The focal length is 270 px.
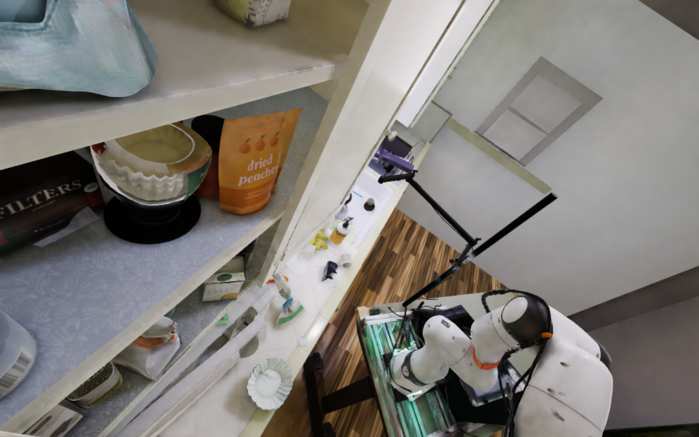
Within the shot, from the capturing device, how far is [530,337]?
1.776 feet

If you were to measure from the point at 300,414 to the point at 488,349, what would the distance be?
1.409 meters

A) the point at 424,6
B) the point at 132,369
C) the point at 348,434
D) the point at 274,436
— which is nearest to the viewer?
the point at 424,6

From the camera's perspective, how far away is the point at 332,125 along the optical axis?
0.378 meters

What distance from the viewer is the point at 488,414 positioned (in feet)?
3.649

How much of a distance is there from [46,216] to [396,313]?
1.186 meters

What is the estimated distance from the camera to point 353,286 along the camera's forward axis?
7.815 feet

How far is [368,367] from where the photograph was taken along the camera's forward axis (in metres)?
1.182

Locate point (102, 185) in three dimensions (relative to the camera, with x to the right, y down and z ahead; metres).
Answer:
(-0.361, -0.048, 0.392)

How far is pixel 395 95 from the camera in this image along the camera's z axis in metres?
0.612

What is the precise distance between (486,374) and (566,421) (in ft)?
1.215

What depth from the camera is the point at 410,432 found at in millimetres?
1012

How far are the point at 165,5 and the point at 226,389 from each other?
967 mm

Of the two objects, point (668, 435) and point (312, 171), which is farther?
point (668, 435)

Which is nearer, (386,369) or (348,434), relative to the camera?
(386,369)

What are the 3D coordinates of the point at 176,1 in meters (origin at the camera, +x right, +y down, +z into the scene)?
(-0.148, -0.186, 0.229)

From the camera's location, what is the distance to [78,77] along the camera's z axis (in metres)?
0.116
